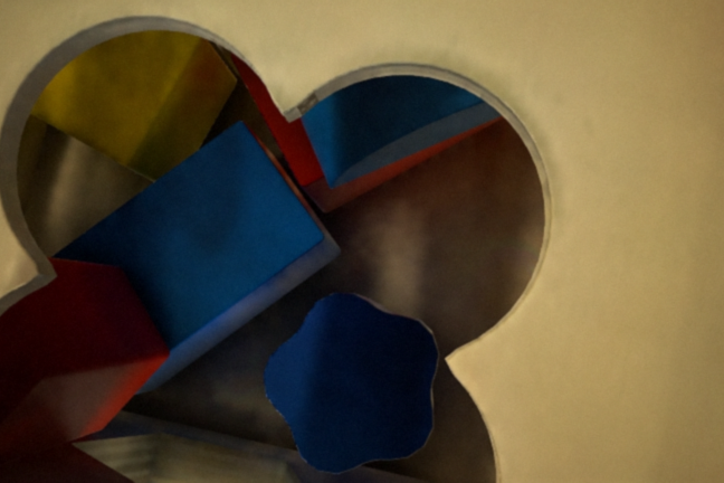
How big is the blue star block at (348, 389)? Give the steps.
Actual size ≈ 3.1 cm
Edges: (342, 472), (357, 294)
Size in pixels = √((357 - 342)² + (472 - 294)²) = 179 px
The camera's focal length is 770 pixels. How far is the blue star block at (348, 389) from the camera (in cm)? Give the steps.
Depth = focal length × actual size / size in pixels = 770 × 3.1 / 179 = 13.3 cm
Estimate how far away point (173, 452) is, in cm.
15.8
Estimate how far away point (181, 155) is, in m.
0.170
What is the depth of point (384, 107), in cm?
12.5
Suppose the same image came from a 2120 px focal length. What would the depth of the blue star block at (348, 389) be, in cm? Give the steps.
Depth = focal length × actual size / size in pixels = 2120 × 3.1 / 179 = 36.7 cm
